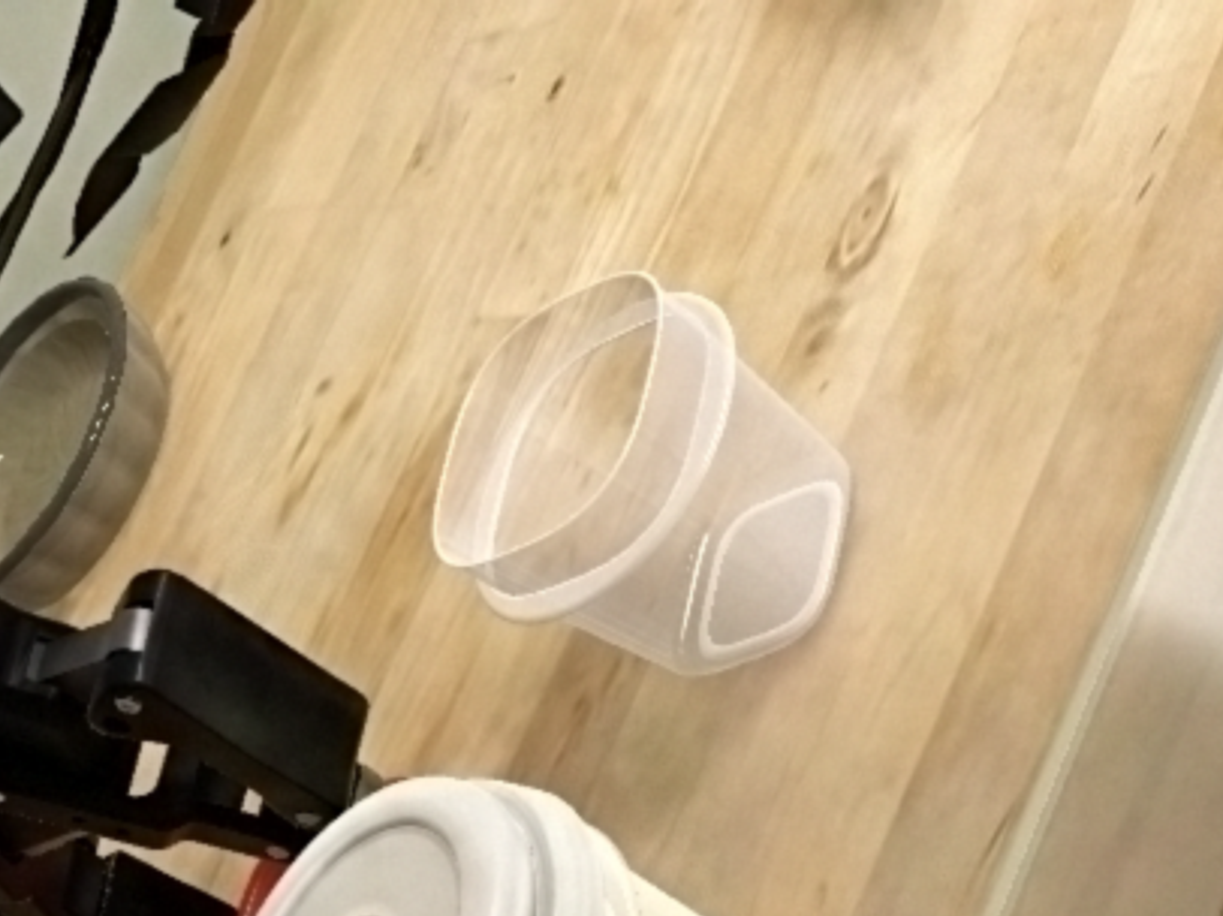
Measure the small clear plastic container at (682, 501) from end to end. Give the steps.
Actual span ≈ 8.2 cm
Edge pixels: (461, 412), (843, 528)
Apparent span = sqrt((843 - 461)^2 + (528 - 412)^2) = 399 px
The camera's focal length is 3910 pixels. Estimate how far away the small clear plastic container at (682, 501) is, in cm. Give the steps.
Depth = focal length * actual span / apparent span = 3910 * 8.2 / 399 = 80.4 cm
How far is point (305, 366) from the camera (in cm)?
100.5
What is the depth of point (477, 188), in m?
0.979
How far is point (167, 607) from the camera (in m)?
0.735
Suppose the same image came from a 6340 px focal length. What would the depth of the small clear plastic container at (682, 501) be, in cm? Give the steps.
Depth = focal length * actual span / apparent span = 6340 * 8.2 / 399 = 130.3 cm
